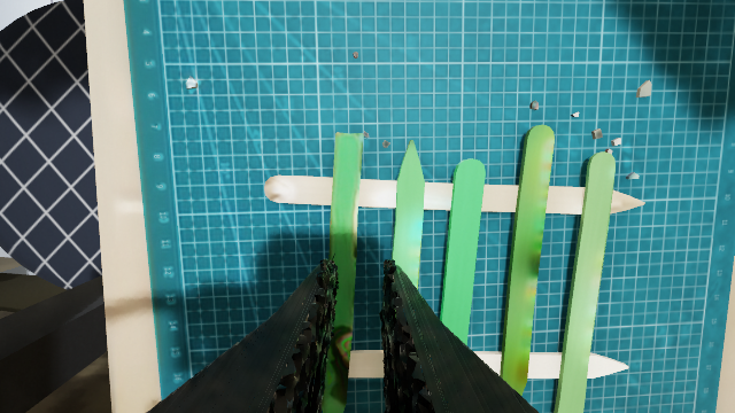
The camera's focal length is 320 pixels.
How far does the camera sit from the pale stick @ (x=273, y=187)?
Estimated at 0.11 meters.
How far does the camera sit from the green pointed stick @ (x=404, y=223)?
Estimated at 0.11 meters.
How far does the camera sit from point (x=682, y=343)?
Estimated at 0.13 meters.
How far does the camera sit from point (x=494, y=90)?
Estimated at 0.11 meters.
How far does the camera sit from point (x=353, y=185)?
Estimated at 0.11 meters.
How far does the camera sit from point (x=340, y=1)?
Estimated at 0.11 meters.
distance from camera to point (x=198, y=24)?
Around 0.10 meters.
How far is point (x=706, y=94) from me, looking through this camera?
The camera is 0.12 meters from point (x=706, y=94).
